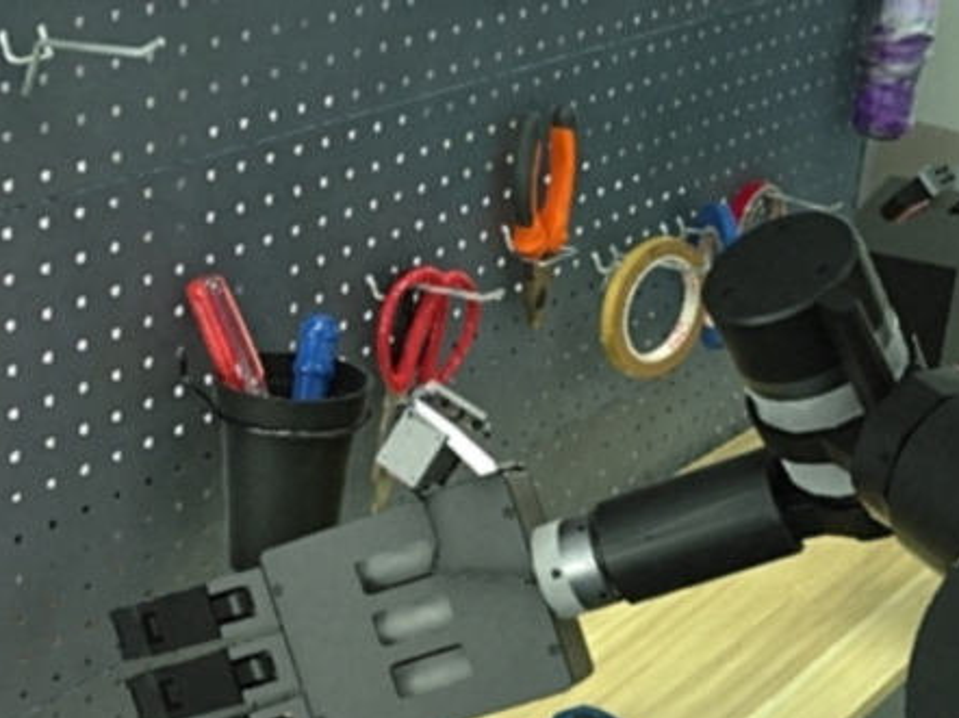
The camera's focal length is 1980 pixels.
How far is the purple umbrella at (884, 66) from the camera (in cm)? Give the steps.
True size ~ 5.5 cm
Opposite edges: (859, 63), (921, 72)
Size in the image = sqrt((921 - 859)**2 + (72 - 63)**2) = 63 px
Distance = focal length * true size / size in the image = 1980 * 5.5 / 63 = 172.9 cm
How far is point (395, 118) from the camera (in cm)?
124.1
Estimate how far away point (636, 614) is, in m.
1.499
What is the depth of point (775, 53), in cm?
164.3
